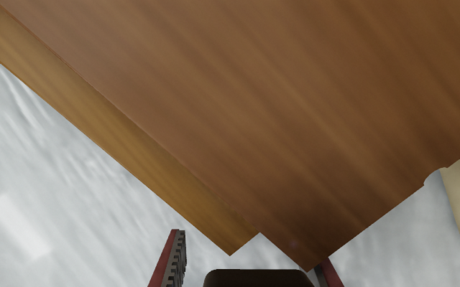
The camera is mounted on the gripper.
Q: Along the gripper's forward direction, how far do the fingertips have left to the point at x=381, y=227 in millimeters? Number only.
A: 18
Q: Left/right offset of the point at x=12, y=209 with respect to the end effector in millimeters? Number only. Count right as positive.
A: -128
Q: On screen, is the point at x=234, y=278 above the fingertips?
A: no
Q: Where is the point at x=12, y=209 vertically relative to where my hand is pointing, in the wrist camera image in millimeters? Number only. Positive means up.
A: 9
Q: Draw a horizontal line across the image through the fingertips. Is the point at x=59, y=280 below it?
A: yes
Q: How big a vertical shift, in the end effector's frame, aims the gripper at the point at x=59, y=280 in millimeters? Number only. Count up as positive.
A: -42
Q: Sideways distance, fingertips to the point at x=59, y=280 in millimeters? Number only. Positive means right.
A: -111
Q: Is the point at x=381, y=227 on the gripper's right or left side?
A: right
